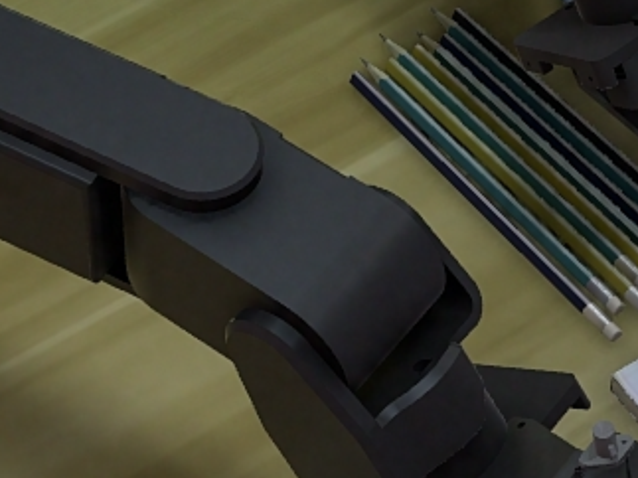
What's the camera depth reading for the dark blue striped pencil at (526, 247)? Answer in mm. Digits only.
1133
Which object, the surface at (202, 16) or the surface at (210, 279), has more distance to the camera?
surface at (202, 16)
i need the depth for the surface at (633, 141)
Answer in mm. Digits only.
1173
